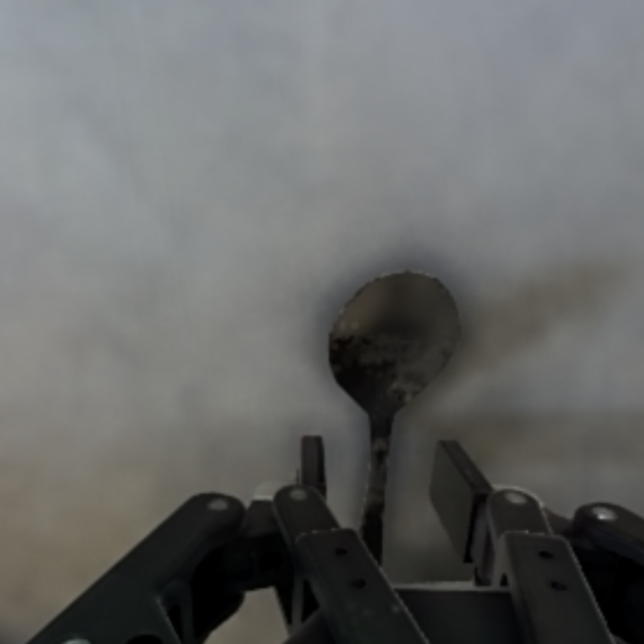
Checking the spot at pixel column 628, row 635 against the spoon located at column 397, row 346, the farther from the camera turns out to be the spoon located at column 397, row 346.
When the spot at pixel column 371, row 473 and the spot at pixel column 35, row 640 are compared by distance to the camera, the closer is the spot at pixel column 35, row 640.
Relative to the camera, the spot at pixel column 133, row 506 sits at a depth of 19.0cm.
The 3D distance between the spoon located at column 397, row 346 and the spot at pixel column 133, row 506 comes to 11.6cm.
